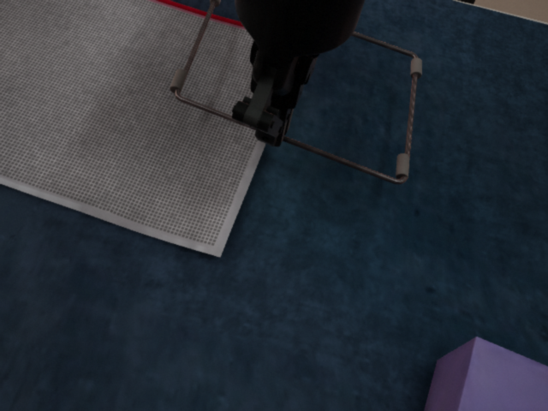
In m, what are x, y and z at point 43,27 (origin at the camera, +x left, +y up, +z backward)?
(0.224, 0.173, -0.523)

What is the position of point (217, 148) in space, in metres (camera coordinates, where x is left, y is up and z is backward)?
(0.049, 0.050, -0.471)

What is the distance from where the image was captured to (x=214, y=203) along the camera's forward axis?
442 mm

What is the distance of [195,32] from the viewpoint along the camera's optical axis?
0.537 metres

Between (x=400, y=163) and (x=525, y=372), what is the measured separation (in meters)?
0.176

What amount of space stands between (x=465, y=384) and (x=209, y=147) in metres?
0.276

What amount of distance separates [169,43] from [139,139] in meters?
0.118

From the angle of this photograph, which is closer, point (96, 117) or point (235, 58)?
point (96, 117)

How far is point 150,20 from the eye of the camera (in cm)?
54.0

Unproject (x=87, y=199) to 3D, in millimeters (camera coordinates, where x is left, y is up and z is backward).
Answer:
(151, 5, -436)

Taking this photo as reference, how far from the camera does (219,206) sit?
1.442 ft

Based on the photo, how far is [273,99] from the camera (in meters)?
0.373

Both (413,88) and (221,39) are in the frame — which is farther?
(221,39)

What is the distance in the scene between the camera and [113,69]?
505mm

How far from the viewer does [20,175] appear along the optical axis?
17.43 inches

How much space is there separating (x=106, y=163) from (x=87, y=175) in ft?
0.063

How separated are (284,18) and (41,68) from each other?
1.011 ft

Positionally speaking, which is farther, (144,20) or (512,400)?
(144,20)

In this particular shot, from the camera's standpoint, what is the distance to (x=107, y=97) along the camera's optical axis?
489 mm

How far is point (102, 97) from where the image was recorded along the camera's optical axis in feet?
1.603

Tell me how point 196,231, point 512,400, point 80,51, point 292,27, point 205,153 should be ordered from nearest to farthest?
1. point 292,27
2. point 512,400
3. point 196,231
4. point 205,153
5. point 80,51

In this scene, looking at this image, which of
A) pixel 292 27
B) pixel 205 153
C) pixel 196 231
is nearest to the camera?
pixel 292 27
